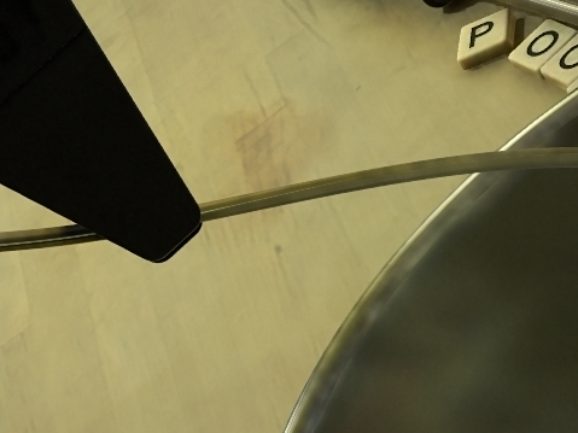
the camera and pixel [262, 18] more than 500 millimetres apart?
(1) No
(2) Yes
(2) Yes
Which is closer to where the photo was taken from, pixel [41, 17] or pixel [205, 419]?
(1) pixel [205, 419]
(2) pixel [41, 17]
(2) pixel [41, 17]
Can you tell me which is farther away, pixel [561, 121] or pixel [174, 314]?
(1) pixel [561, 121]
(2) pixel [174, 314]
(2) pixel [174, 314]
